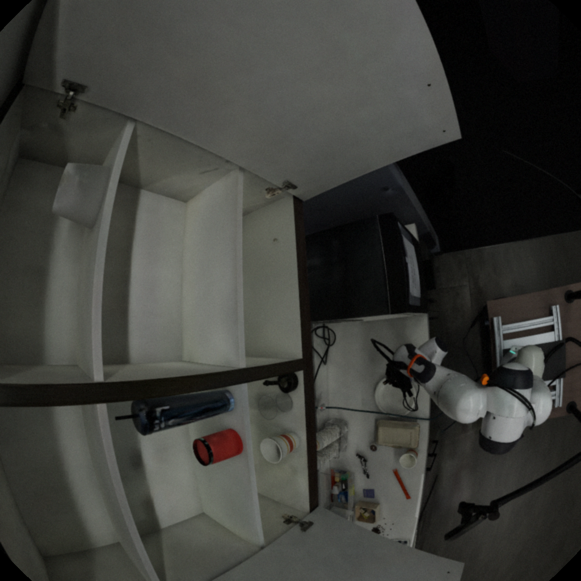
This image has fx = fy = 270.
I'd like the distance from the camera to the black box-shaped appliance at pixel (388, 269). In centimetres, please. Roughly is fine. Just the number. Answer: 89
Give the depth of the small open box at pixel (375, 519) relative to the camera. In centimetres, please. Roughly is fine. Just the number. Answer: 114
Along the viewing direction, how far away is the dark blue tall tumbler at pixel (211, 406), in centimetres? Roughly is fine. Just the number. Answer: 58
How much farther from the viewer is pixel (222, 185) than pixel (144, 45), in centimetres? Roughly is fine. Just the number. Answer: 48
